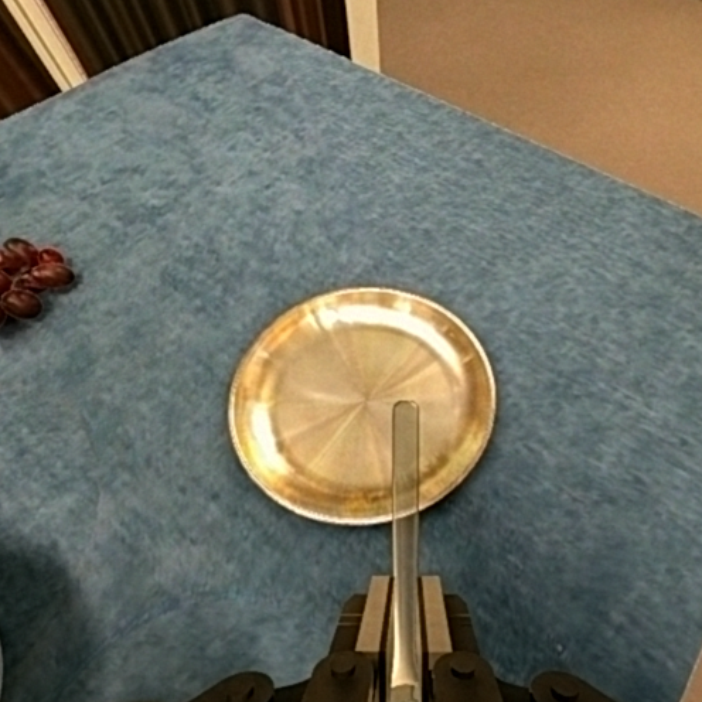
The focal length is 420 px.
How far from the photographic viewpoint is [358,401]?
23.6cm

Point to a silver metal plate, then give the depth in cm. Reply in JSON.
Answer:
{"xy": [290, 425], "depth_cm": 23.2}

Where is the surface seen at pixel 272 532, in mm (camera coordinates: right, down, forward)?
(-36, 88, 202)

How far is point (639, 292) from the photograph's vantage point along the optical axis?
0.26 metres

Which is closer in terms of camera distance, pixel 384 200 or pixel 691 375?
pixel 691 375

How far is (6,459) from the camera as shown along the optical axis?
24.3cm

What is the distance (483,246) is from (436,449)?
6.00 inches

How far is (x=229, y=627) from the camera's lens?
181mm

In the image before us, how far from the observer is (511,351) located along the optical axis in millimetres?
242

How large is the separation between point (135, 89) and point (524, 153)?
0.35 m

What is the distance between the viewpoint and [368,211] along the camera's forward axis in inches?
12.70

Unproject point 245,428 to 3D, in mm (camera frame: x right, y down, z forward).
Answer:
(-52, 41, 226)

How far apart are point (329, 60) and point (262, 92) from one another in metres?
0.08

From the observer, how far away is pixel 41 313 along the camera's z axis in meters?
0.30

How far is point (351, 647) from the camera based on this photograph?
0.09 metres

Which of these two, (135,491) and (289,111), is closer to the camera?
(135,491)

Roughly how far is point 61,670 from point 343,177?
33.3 cm

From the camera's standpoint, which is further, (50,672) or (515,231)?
(515,231)
